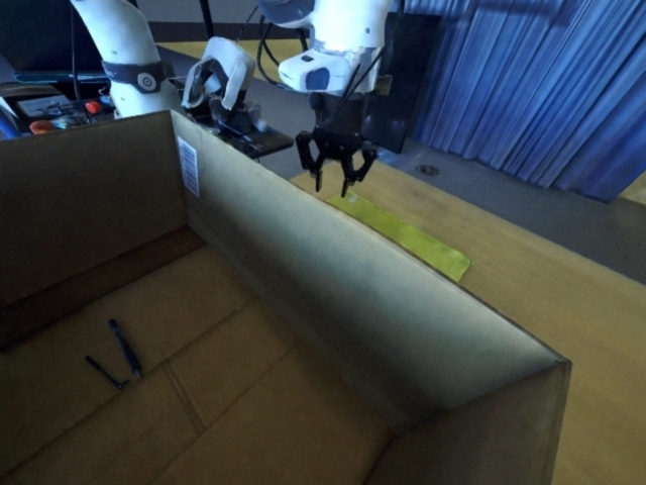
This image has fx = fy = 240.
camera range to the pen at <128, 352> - 32.8 centimetres
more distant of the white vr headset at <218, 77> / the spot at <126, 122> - the white vr headset at <218, 77>
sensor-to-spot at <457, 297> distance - 14.0 centimetres
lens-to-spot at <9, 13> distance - 65.1 centimetres
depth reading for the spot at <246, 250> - 30.2 centimetres
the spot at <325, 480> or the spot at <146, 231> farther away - the spot at <146, 231>
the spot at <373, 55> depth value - 28.6 centimetres
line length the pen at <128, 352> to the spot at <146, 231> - 17.7 centimetres
